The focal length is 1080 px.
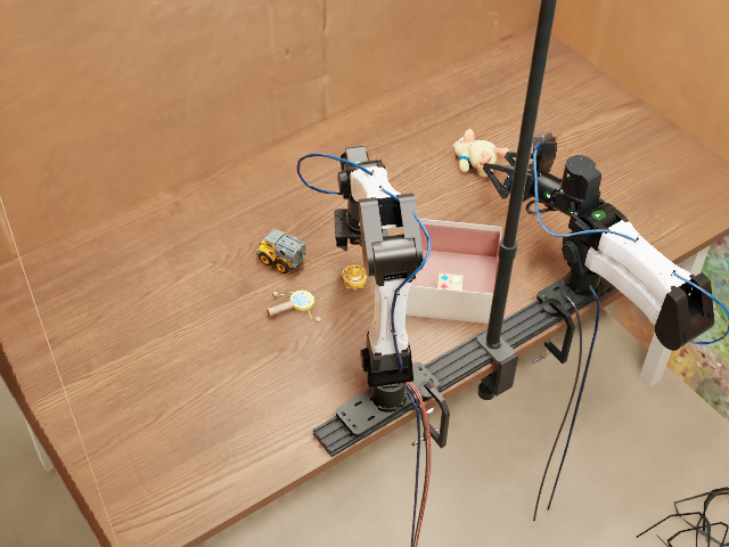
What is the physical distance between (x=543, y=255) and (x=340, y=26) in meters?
0.692

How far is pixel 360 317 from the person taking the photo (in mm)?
2188

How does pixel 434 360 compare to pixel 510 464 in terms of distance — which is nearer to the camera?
pixel 434 360

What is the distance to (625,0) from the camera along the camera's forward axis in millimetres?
2571

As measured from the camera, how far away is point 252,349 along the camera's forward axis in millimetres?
2128

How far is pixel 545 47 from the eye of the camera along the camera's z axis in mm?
1578

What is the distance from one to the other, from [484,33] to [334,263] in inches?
33.48

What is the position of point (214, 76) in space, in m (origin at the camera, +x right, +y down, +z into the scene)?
(-0.320, -0.420, 2.303)

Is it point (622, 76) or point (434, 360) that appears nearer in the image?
point (434, 360)

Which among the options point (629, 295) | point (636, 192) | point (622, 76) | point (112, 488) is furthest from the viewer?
point (622, 76)

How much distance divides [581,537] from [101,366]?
4.301 ft

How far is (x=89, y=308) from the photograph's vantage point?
2192mm

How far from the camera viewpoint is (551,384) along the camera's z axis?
3026mm

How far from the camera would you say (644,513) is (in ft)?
9.042

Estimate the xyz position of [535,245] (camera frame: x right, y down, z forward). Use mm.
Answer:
(370, -60, 2332)

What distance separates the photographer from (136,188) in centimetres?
236.7

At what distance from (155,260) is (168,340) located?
0.223 metres
